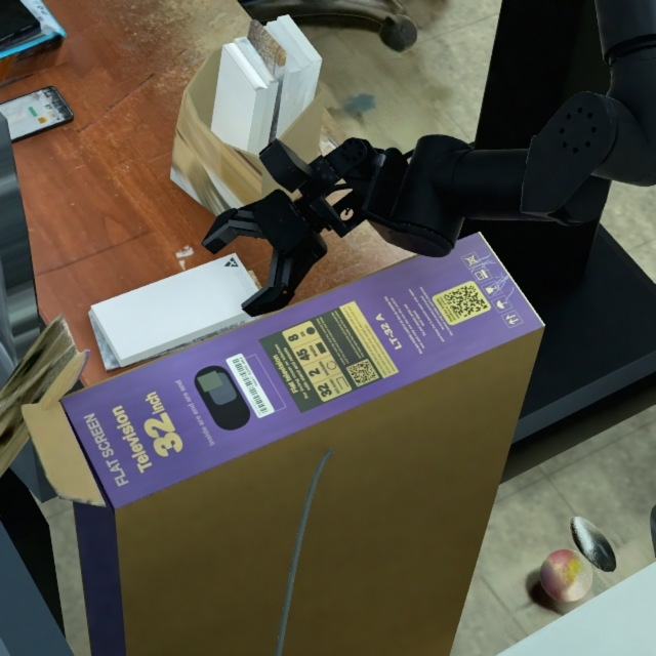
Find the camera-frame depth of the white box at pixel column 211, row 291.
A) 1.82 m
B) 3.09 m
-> A)
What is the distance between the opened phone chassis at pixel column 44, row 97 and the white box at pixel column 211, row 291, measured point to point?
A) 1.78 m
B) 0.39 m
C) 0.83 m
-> B)
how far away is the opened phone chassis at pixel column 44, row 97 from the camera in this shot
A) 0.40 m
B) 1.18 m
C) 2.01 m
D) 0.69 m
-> C)
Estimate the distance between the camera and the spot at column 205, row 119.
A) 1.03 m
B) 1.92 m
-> B)
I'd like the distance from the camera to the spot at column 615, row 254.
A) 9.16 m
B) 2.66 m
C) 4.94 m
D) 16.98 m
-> B)
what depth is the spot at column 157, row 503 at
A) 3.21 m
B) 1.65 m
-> B)
